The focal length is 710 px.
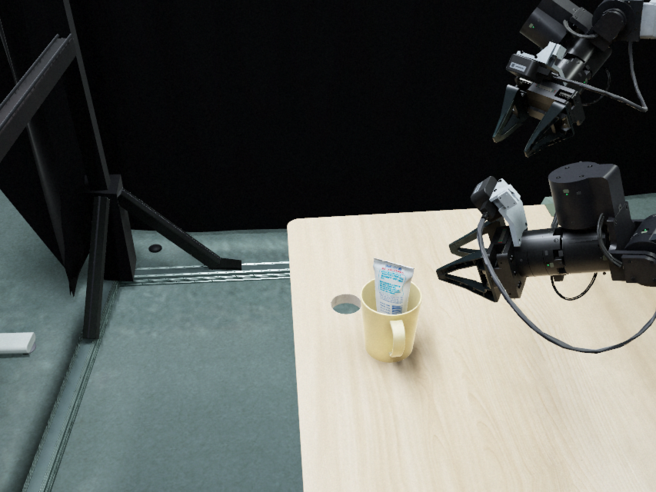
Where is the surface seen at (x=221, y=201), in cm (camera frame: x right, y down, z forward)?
(-36.1, -14.9, 238.5)

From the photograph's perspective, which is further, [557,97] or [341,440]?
[557,97]

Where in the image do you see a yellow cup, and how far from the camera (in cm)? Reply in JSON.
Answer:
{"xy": [387, 346], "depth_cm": 101.2}

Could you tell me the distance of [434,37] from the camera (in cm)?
210.1

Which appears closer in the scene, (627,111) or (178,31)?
(178,31)

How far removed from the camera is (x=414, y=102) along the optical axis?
86.99 inches

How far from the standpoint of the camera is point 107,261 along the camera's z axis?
2.169m

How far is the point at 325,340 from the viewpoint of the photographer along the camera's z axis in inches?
42.41

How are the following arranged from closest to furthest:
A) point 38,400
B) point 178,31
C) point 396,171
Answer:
point 38,400, point 178,31, point 396,171

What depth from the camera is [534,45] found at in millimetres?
2179

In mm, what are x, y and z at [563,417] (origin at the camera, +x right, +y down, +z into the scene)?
(314, 229, 949)

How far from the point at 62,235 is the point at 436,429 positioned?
1531mm

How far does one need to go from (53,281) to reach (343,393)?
61.68 inches

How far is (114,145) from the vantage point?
2.284 m

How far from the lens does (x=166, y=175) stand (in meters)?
2.326

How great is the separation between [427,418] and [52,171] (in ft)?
5.030

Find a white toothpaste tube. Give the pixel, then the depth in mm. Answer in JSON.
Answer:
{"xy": [390, 285], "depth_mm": 983}

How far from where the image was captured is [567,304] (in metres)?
1.135

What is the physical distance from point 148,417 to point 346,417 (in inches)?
38.59
